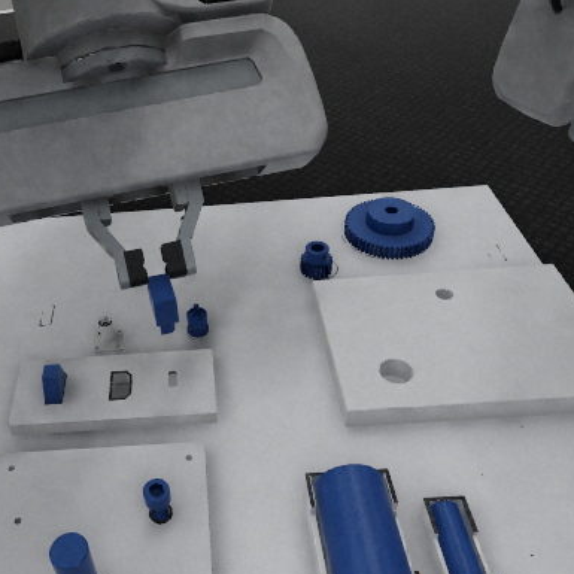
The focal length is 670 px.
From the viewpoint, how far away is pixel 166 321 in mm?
332

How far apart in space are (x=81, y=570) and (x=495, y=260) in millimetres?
334

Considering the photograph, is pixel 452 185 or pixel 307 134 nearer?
pixel 307 134

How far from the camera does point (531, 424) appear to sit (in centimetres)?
37.2

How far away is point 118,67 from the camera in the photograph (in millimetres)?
320

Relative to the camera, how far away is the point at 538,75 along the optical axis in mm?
291

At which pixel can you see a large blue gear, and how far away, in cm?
[388, 234], 47.5 cm

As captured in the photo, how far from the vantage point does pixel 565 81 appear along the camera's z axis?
284mm

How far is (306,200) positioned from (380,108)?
185mm

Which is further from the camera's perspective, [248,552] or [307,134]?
[307,134]

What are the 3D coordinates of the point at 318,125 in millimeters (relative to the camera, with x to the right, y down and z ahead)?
(14, -81, 344)

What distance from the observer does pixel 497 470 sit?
35.0 centimetres

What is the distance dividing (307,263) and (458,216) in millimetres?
129

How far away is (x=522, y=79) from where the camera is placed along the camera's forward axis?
297 millimetres

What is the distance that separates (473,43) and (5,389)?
636mm

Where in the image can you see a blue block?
(163, 295)

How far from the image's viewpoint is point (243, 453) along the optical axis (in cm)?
34.8

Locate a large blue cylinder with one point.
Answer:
(386,571)

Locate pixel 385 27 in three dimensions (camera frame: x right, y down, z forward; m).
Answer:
(0.112, -0.308, 0.819)

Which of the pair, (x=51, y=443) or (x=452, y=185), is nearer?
(x=51, y=443)

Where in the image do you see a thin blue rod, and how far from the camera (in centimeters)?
[455,547], 30.4 centimeters
